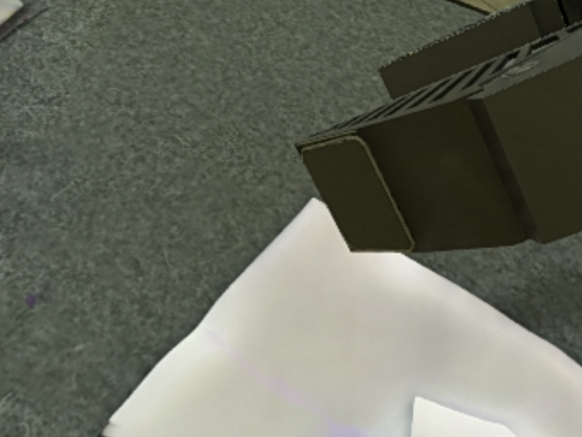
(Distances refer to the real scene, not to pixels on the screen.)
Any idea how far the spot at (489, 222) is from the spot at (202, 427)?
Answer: 27.6 cm
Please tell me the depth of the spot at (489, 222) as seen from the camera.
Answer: 7.6 cm
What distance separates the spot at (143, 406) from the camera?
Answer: 32.4 cm
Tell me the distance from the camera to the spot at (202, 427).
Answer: 31.4 cm
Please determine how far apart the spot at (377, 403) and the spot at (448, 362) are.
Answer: 5.2 cm
